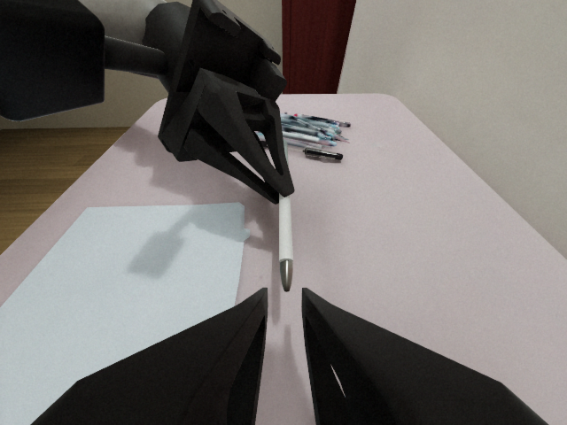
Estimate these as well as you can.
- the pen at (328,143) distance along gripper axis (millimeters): 210
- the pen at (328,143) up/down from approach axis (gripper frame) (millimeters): up: 135
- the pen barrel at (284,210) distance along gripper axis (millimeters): 32
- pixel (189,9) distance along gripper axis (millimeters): 48
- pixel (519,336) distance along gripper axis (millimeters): 37
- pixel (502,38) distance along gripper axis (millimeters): 176
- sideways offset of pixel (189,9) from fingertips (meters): left: 0.066
